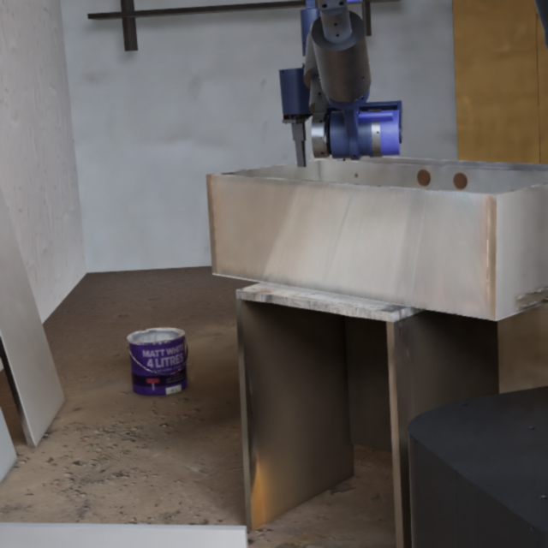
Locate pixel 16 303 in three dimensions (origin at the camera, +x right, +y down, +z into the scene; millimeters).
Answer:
(-736, 85, 3183)

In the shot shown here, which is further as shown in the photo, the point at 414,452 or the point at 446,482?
the point at 414,452

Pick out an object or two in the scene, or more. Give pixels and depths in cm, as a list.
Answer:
- purple paint can (164, 368): 341.8 cm

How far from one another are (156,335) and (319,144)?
1.860 meters

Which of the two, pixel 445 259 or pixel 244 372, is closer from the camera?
pixel 445 259

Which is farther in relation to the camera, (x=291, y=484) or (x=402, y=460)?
(x=291, y=484)

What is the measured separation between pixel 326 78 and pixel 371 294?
61.3cm

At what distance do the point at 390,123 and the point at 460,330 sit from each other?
607 millimetres

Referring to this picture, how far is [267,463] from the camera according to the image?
2460 millimetres

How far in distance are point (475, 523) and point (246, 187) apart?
998mm

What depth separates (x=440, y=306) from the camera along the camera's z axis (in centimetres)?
204.2

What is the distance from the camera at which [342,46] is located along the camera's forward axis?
5.228 ft

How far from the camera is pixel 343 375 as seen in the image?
2629mm

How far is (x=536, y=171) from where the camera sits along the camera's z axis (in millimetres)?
2253

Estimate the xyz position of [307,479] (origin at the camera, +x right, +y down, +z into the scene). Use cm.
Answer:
(7.8, 47.7, 257.7)

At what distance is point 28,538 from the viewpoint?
1927 mm

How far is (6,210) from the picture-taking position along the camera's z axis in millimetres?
3307

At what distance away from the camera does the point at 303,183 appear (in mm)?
2248
